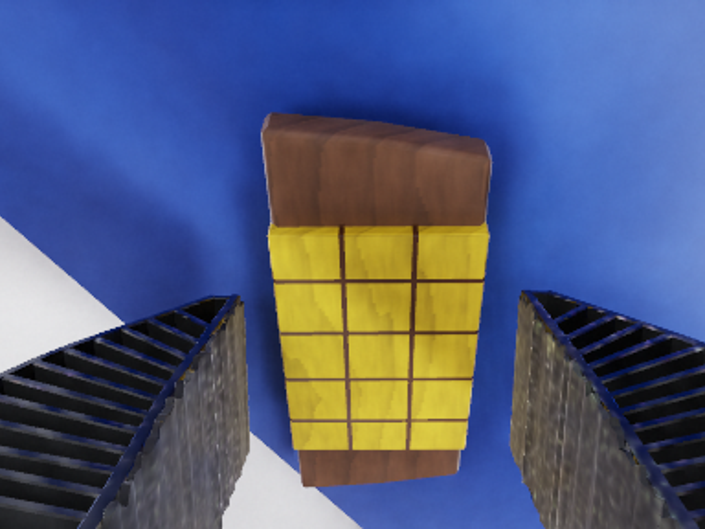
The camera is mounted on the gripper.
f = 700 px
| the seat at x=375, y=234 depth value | 9.5 cm. |
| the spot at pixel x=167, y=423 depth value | 6.9 cm. |
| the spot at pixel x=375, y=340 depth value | 10.6 cm. |
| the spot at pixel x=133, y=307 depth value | 11.7 cm. |
